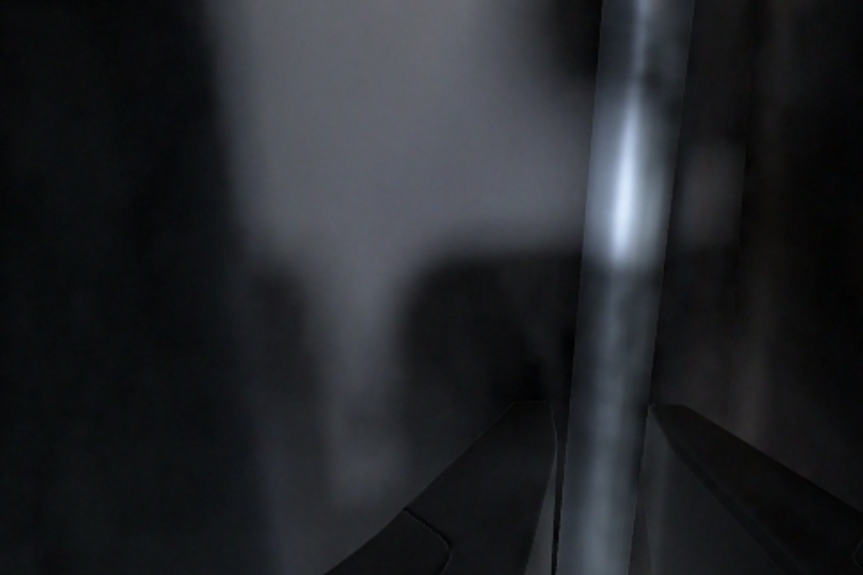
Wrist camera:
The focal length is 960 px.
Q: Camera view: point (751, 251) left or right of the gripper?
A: Right.
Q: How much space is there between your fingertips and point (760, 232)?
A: About 3 cm.
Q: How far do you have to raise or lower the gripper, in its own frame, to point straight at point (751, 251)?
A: 2 cm up.
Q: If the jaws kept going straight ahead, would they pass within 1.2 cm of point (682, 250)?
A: Nope.
